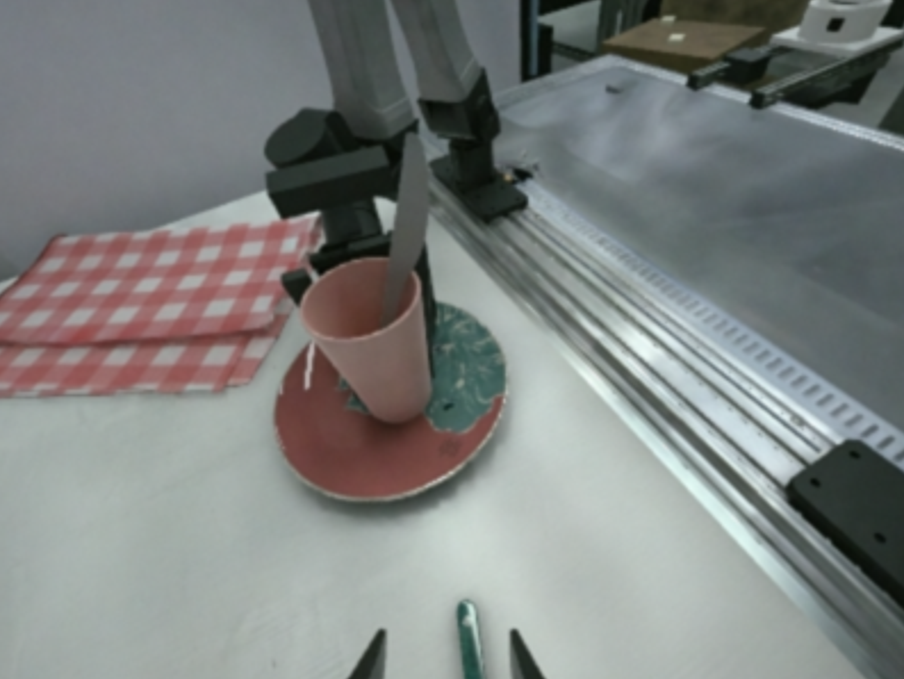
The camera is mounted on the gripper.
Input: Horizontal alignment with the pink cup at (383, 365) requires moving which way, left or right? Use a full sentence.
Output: In the photo, the pink cup at (383, 365) is found to the left of the gripper.
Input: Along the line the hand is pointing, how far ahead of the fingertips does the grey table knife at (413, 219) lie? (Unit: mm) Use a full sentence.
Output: The axial distance from the jaws to the grey table knife at (413, 219) is 90 millimeters.
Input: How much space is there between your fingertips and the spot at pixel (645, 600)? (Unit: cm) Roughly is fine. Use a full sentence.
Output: The straight-line distance between the gripper tips and the spot at pixel (645, 600) is 17 centimeters.
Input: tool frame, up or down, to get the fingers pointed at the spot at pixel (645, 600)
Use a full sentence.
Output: In gripper coordinates, the vertical direction toward the spot at pixel (645, 600) is down.
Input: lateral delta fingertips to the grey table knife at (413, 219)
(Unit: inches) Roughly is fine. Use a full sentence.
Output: The horizontal offset in the image from the tool tip to the grey table knife at (413, 219) is 1 inch left.
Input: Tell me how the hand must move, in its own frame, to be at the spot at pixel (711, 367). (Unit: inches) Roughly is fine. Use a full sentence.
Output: The TCP reaches the spot at pixel (711, 367) after a tool-frame translation of 9 inches right, 5 inches up and 8 inches forward.
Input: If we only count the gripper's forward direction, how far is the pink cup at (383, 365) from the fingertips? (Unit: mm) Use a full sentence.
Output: The forward distance from the fingertips along the approach axis to the pink cup at (383, 365) is 120 millimeters.
